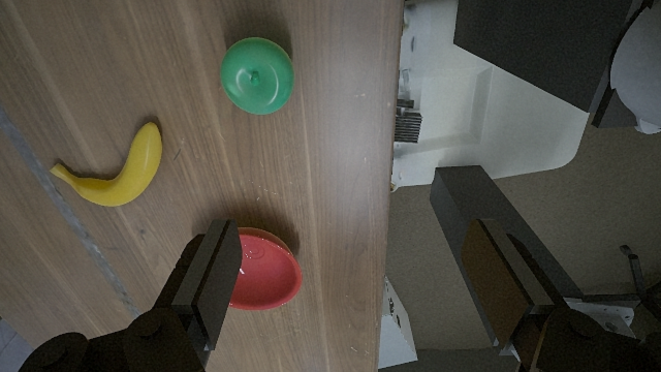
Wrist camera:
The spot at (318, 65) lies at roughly 0.339 metres from the camera.
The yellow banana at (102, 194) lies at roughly 0.396 metres from the camera.
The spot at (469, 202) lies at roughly 0.820 metres from the camera.
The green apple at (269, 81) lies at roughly 0.281 metres from the camera.
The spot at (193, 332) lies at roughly 0.081 metres from the camera.
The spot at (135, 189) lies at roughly 0.392 metres from the camera.
